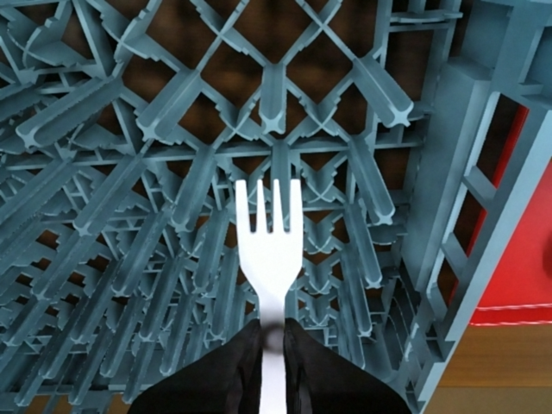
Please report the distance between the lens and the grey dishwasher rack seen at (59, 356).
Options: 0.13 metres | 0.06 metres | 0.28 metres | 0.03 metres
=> 0.28 metres
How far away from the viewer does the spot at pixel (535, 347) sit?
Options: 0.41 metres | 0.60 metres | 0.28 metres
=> 0.41 metres
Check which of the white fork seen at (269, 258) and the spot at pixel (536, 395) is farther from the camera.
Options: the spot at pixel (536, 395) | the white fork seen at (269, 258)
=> the spot at pixel (536, 395)
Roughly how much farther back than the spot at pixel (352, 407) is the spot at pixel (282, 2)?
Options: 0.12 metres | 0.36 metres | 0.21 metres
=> 0.12 metres
